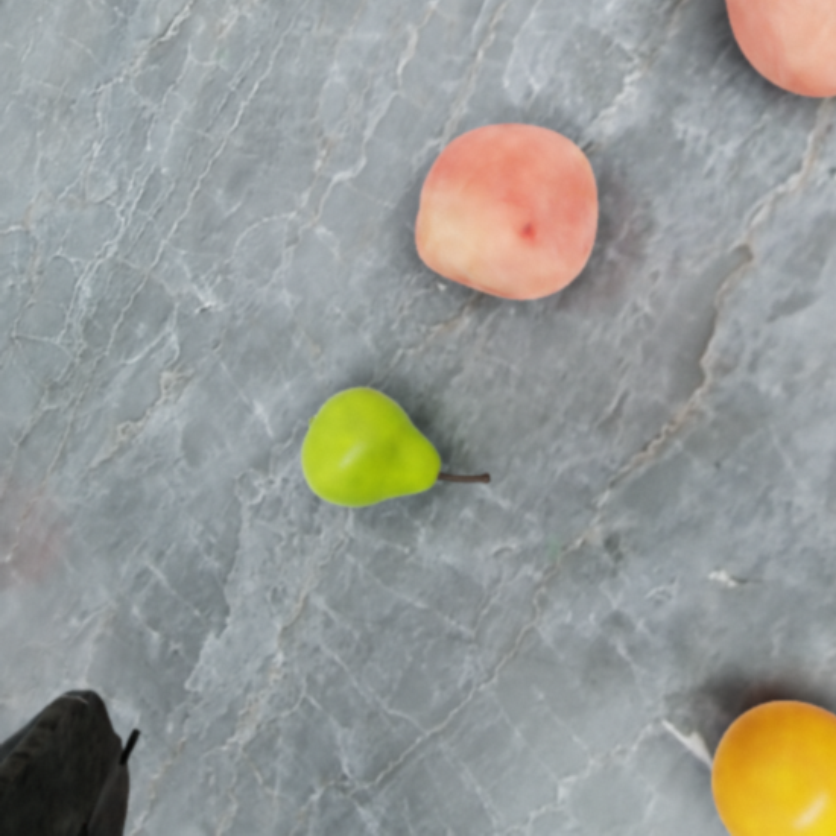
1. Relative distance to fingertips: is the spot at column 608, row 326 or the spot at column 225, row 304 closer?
the spot at column 608, row 326
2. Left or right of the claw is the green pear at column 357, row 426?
left
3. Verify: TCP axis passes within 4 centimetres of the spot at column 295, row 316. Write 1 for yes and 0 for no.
0
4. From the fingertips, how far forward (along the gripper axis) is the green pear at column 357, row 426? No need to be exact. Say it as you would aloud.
thirteen centimetres
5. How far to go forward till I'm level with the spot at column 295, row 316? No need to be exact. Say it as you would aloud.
seventeen centimetres
